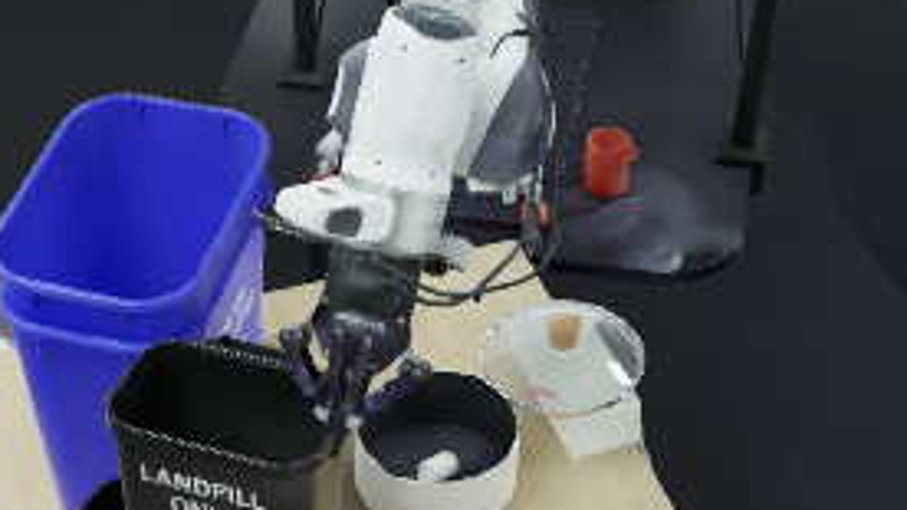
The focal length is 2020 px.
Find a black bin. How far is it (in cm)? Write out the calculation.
Position in the image: (195, 412)
Edge pixels: (108, 423), (341, 487)
Apparent span = √((341 − 108)² + (487 − 423)²) = 242 px
Real span ≈ 20.4 cm
Distance = focal length × real span ÷ apparent span = 2020 × 20.4 ÷ 242 = 170.3 cm
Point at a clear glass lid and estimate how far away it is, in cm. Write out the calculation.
Position in the image: (557, 370)
Edge pixels: (479, 358), (643, 358)
Apparent span = 643 − 479 = 164 px
Real span ≈ 16.8 cm
Distance = focal length × real span ÷ apparent span = 2020 × 16.8 ÷ 164 = 206.9 cm
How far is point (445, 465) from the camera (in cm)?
204.8
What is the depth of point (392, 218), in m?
1.55
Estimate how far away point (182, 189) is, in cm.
199.1
